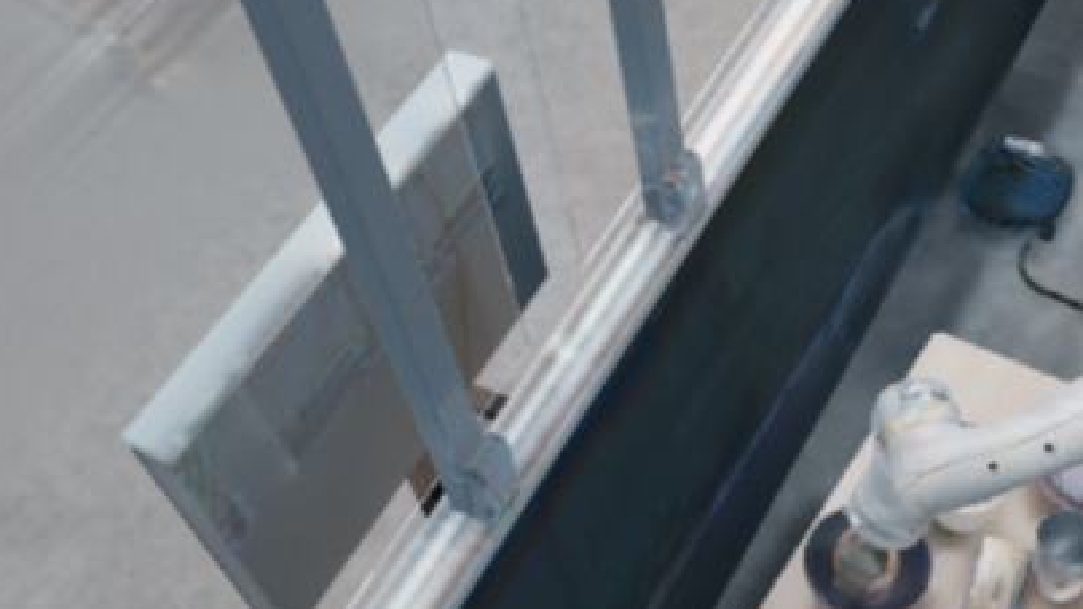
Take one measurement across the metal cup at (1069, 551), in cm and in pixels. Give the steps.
Real size: about 10.5 cm
Endpoints: (1069, 510), (1069, 600)
Apparent size = 600 - 510 = 90 px
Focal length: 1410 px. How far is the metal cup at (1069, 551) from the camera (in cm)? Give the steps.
Depth = focal length * real size / apparent size = 1410 * 10.5 / 90 = 164.5 cm
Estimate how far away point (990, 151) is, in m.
2.554
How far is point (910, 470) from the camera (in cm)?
127.8
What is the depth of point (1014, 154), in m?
2.542
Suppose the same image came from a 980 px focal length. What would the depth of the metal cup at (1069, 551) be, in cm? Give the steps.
Depth = focal length * real size / apparent size = 980 * 10.5 / 90 = 114.3 cm
